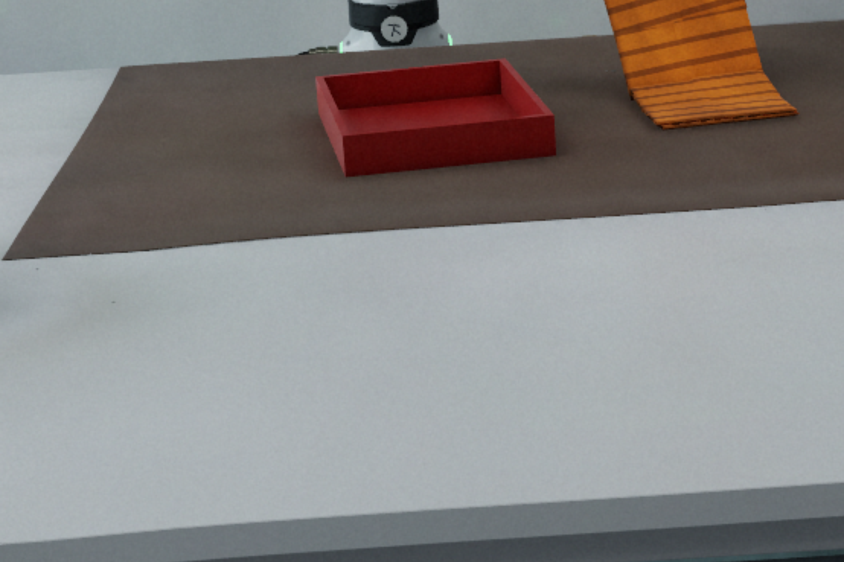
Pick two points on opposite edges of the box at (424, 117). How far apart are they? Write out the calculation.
True size ~ 23.8 cm
Edge pixels: (324, 127), (546, 105)
Size in pixels = sqrt((546 - 324)**2 + (127 - 105)**2) = 223 px
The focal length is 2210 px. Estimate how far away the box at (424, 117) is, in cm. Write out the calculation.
Distance = focal length * true size / size in pixels = 2210 * 23.8 / 223 = 235.9 cm
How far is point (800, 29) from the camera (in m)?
2.76
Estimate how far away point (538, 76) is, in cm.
259.5
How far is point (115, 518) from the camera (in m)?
1.45
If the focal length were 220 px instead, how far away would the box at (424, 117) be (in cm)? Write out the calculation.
Distance = focal length * true size / size in pixels = 220 * 23.8 / 223 = 23.5 cm
